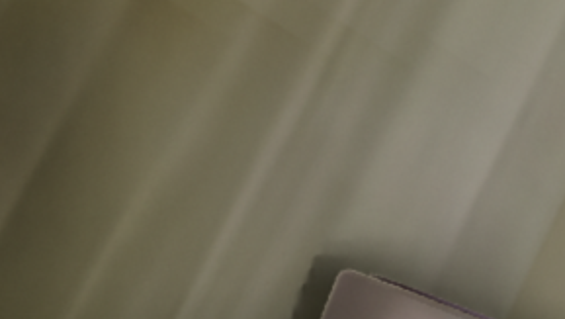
> How far does the point at column 339, row 304 lie from the point of view of this shot?
About 0.277m
> Please tell me the depth of the point at column 391, row 306 as seen from the camera.
About 0.258m
> the depth at the point at column 386, row 304?
About 0.259m
> Let me know the depth of the point at column 350, row 278.
About 0.277m
